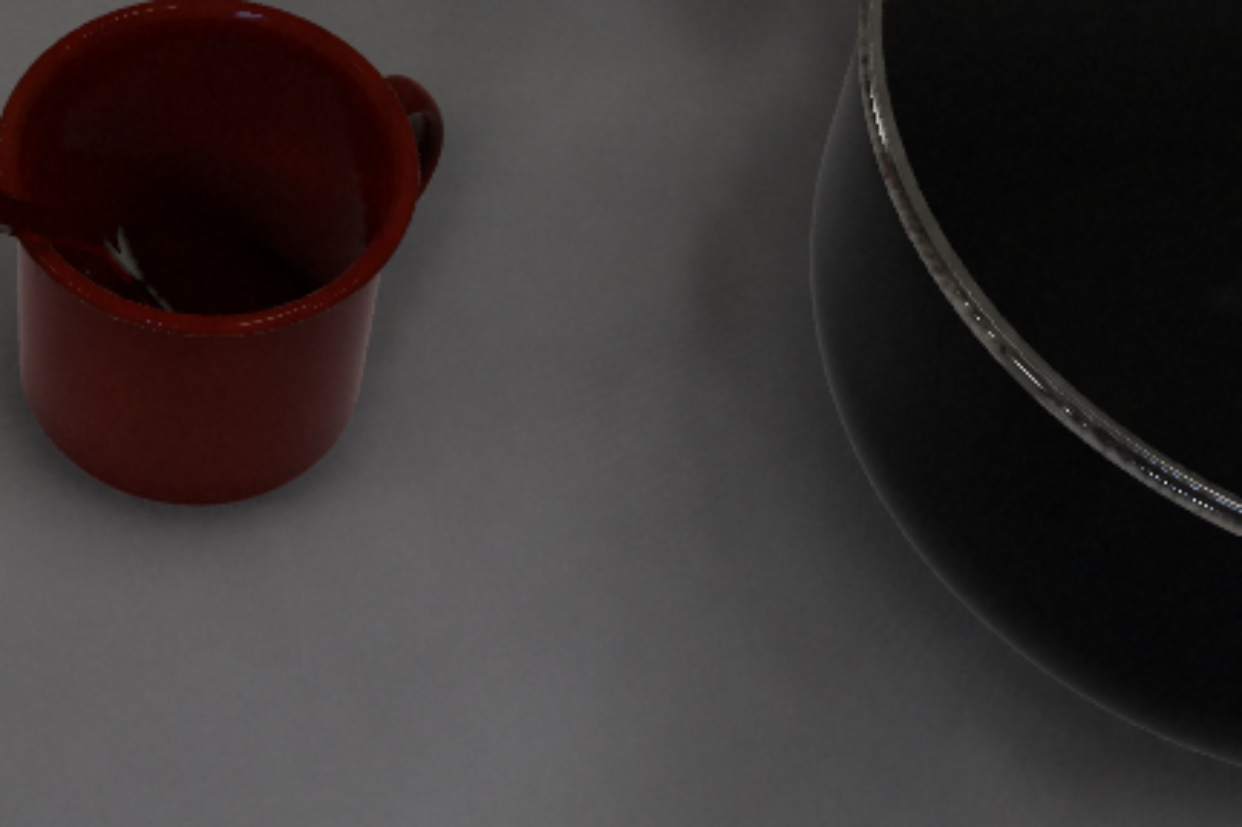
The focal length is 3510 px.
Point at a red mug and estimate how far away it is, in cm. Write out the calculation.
Position in the image: (159, 110)
Endpoints: (101, 483), (265, 6)
Apparent span = sqrt((265 - 101)^2 + (483 - 6)^2) = 504 px
Real span: about 11.3 cm
Distance = focal length * real span / apparent span = 3510 * 11.3 / 504 = 78.7 cm
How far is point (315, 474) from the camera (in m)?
0.806
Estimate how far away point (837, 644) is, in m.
0.786
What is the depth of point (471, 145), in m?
0.863
